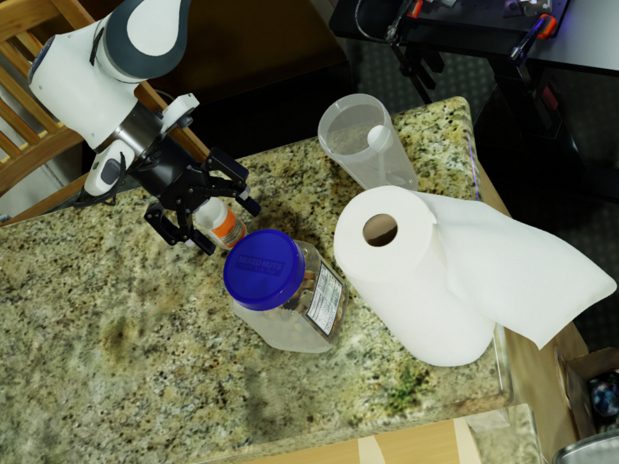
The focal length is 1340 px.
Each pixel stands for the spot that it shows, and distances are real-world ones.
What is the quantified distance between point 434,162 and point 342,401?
1.265ft

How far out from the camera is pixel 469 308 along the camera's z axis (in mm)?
1745

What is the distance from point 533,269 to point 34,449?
0.815m

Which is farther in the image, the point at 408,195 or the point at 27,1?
the point at 27,1

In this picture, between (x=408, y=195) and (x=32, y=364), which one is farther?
(x=32, y=364)

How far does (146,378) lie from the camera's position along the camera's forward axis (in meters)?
2.024

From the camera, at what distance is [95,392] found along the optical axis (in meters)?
2.050

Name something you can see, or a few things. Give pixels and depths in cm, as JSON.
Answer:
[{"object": "clear cup", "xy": [354, 122], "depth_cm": 191.8}, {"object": "paper towel roll", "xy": [424, 285], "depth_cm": 163.7}]

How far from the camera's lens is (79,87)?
1.681 meters

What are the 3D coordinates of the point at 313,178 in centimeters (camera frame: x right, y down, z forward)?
(0.7, -8.2, 206.8)

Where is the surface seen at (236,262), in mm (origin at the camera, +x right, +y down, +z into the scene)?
(-99, 42, 1838)

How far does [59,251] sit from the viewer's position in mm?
2204

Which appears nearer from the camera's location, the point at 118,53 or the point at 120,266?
the point at 118,53

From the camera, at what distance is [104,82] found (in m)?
1.697

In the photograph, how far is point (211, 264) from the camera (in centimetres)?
207.1

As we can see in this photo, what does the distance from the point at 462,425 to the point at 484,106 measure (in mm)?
1426

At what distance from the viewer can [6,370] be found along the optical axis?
2137 mm

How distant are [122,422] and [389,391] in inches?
16.67
